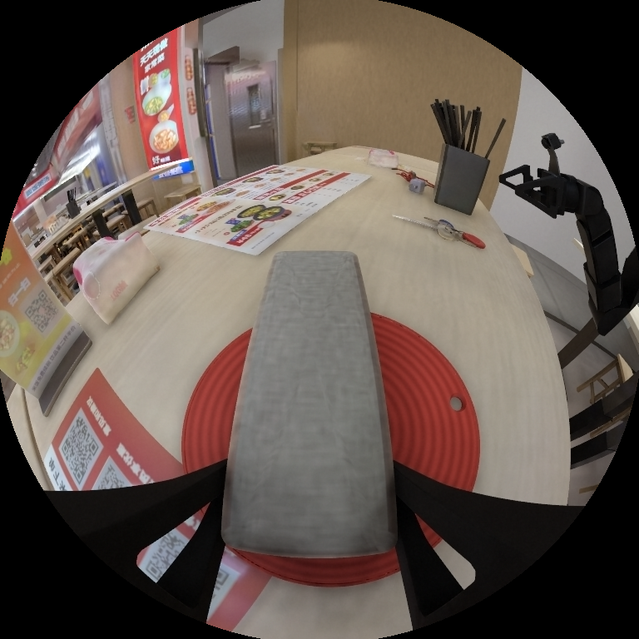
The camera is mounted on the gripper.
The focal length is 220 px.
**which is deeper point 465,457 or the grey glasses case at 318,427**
point 465,457

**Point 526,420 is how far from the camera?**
10.2 centimeters

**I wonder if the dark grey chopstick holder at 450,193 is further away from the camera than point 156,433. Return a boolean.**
true

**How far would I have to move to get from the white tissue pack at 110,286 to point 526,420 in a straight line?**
37.1 centimeters

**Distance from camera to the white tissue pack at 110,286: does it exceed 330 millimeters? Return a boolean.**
false

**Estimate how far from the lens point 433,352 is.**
14.0 centimeters

